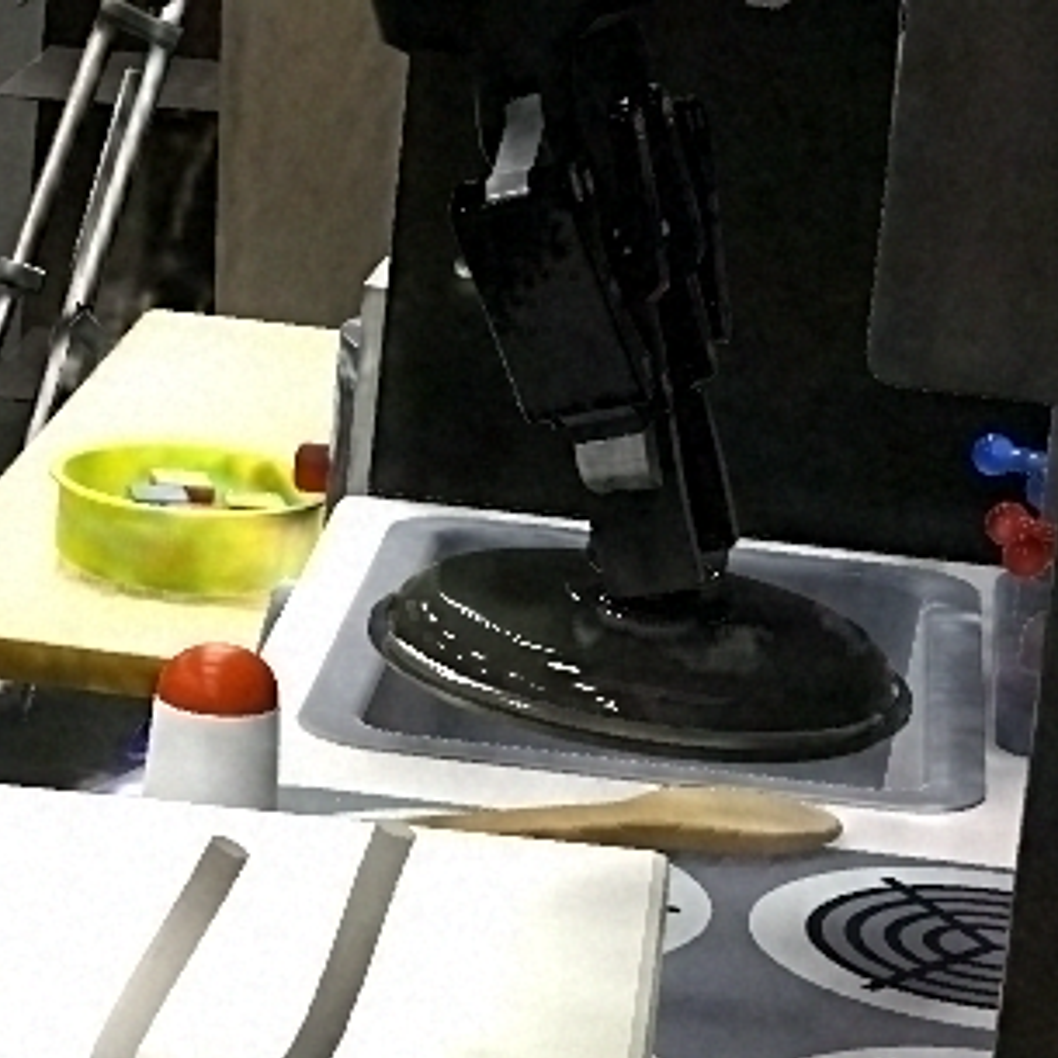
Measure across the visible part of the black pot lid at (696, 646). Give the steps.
True span ≈ 11.4 cm
Endpoints: (374, 646), (880, 646)
Span in the image = 880 - 374 = 506 px
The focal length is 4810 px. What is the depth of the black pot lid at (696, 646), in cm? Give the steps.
Distance from the camera = focal length × true span / span in the image = 4810 × 11.4 / 506 = 108.4 cm
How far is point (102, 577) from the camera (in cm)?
204.0
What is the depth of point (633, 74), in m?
1.066
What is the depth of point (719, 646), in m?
1.050
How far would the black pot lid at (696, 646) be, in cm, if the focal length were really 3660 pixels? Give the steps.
Distance from the camera = focal length × true span / span in the image = 3660 × 11.4 / 506 = 82.5 cm
